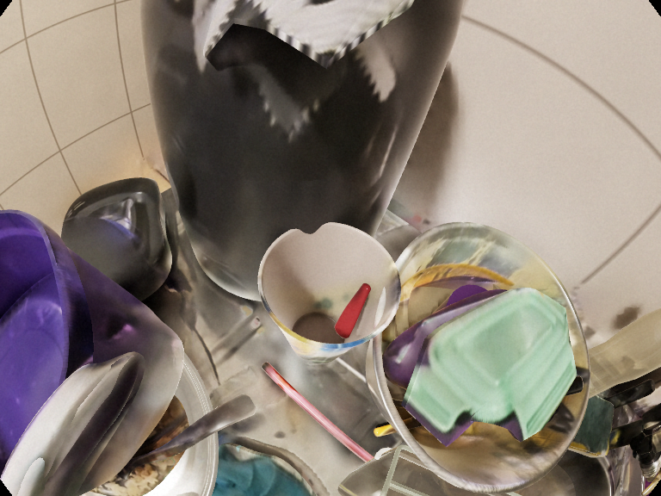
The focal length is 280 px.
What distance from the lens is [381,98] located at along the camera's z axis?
12.3 cm

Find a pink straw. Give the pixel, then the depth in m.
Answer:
(305, 401), 0.212 m

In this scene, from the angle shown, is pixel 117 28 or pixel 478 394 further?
pixel 117 28

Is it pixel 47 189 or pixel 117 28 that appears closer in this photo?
pixel 117 28

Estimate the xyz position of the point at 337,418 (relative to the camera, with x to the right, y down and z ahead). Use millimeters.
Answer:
(6, 151, 213)

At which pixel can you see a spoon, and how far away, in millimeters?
(240,412), 160 millimeters

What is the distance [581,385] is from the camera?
0.514ft

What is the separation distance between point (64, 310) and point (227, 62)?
11.7 cm

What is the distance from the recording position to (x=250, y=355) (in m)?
0.24

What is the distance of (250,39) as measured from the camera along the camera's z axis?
3.30 inches

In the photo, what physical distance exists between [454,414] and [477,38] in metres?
0.31

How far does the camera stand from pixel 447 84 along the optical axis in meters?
0.23

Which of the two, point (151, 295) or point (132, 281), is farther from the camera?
point (151, 295)

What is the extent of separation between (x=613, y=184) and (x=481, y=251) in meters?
0.16

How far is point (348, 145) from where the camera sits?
5.46 inches

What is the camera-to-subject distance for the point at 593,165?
0.17 meters

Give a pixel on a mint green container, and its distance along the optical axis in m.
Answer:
(526, 333), 0.179 m

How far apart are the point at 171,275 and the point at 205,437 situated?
180mm

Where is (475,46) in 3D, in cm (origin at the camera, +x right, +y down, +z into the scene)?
(13.5, -18.8, 18.6)

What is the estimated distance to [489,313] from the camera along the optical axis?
0.608 ft
